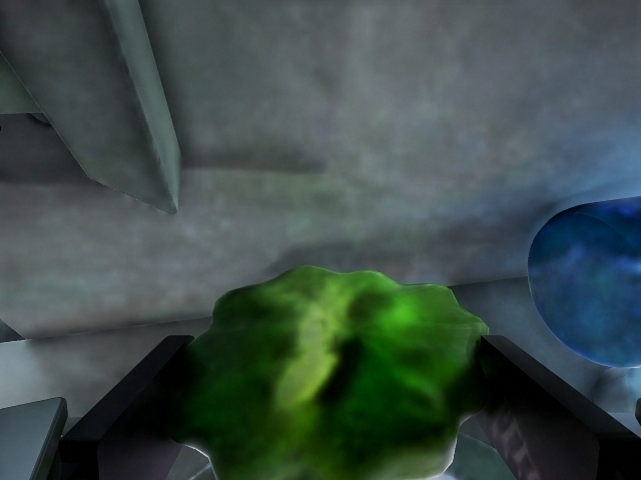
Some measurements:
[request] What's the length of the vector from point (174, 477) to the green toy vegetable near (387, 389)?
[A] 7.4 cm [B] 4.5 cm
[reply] A
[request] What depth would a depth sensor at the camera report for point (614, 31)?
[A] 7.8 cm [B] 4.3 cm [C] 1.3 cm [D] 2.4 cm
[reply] A
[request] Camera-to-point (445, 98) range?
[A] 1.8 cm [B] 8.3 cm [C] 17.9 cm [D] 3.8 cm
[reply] B
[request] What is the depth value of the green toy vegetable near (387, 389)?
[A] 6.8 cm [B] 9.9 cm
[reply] A
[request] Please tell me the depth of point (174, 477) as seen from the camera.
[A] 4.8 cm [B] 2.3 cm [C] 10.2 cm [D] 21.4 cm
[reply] C
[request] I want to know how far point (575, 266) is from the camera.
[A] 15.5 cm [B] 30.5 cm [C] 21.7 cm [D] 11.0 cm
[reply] D
